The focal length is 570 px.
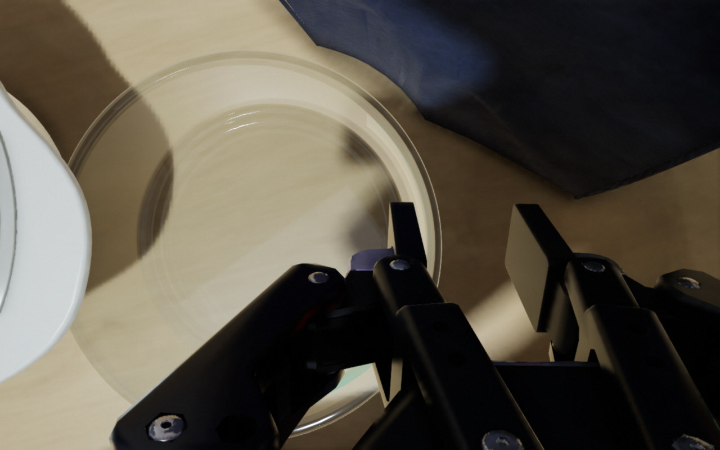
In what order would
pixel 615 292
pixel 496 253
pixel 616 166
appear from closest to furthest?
pixel 615 292
pixel 616 166
pixel 496 253

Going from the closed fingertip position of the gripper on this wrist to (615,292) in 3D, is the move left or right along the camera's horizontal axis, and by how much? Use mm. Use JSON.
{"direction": "right", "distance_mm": 23}

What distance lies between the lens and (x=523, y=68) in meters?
0.19

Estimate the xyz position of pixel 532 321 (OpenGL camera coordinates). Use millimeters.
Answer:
(45, -25, -147)

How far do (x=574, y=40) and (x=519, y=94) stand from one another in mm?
55

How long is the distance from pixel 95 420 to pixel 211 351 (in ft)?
0.77

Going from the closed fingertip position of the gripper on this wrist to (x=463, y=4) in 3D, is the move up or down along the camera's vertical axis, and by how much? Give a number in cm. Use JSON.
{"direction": "up", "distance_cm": 6.7}

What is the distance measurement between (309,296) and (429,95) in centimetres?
15.7

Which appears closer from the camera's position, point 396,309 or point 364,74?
point 396,309

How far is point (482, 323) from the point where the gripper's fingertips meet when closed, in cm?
12.3

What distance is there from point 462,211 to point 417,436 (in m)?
0.20

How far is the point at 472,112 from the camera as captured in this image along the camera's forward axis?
24.3cm

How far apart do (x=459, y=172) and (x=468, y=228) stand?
28 mm

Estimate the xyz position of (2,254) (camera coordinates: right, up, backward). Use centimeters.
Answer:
(-13.1, -1.1, -20.8)

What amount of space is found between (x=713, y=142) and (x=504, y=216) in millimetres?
139

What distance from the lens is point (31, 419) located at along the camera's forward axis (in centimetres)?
29.1

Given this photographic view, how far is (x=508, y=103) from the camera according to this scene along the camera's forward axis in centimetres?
21.5

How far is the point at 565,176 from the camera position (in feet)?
0.83

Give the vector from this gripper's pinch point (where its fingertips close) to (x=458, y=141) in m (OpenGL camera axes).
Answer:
(0.018, 0.043, -0.108)

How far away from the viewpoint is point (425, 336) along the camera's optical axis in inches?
3.78

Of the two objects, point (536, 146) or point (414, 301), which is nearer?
point (414, 301)

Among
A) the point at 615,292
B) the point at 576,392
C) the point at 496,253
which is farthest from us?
the point at 496,253

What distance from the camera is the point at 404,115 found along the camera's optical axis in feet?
0.93

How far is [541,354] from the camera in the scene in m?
0.28

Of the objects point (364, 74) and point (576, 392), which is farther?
point (364, 74)

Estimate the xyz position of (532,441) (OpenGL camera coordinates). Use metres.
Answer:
(0.023, -0.029, -0.076)

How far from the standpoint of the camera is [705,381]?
0.417 ft
